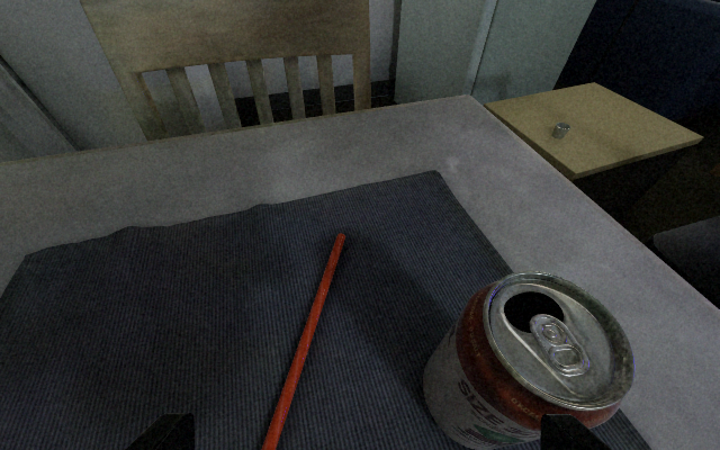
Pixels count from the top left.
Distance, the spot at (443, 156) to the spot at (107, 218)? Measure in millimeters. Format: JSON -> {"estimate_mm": 406}
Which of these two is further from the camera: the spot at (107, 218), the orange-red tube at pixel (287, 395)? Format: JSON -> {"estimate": "spot at (107, 218)"}
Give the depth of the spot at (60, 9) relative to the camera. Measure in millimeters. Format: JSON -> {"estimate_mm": 1119}
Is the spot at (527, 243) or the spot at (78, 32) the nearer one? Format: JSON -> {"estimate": "spot at (527, 243)"}
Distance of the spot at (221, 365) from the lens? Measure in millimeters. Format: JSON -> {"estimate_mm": 220}
